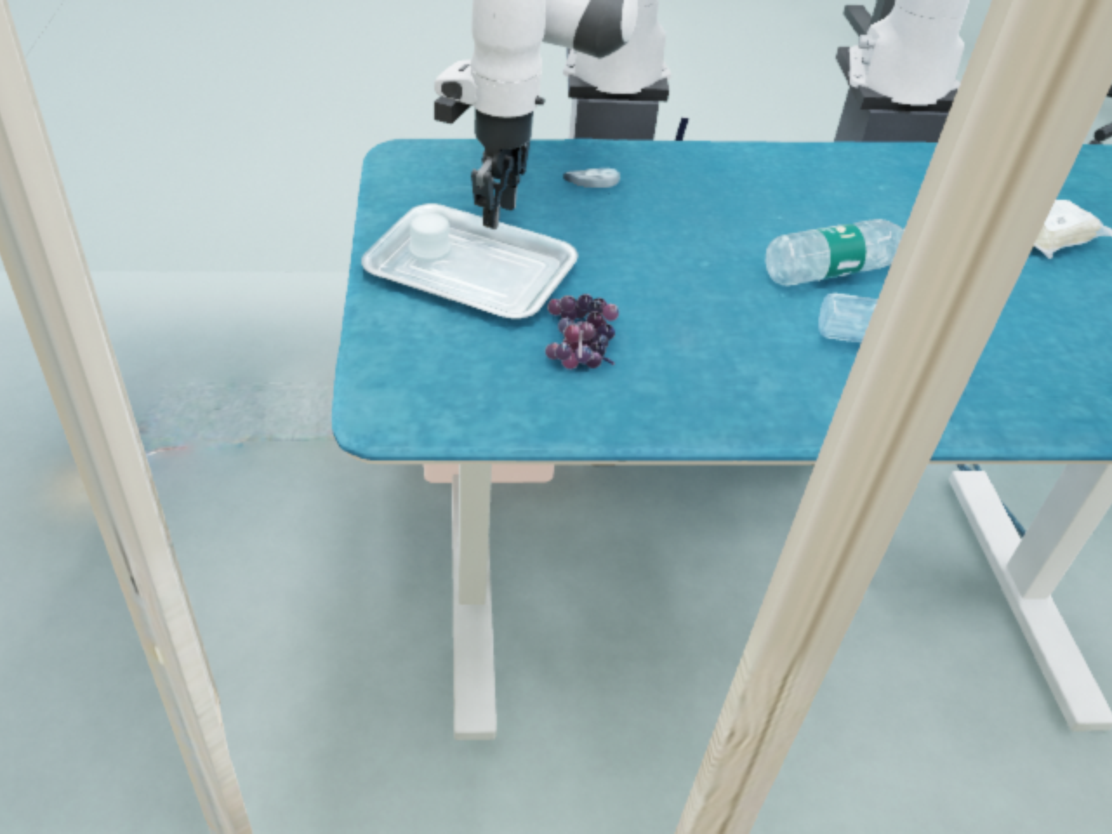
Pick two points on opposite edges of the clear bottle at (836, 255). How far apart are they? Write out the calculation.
True span ≈ 6.7 cm
Edges: (831, 226), (840, 276)
Apparent span = sqrt((840 - 831)^2 + (276 - 226)^2) = 51 px
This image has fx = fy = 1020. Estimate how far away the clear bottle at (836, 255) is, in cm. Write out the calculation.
Depth = focal length * true span / apparent span = 1020 * 6.7 / 51 = 134.0 cm
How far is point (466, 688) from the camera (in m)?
1.722
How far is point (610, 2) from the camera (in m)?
1.208
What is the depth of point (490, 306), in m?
1.290
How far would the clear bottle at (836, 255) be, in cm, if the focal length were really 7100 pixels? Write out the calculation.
Depth = focal length * true span / apparent span = 7100 * 6.7 / 51 = 932.7 cm
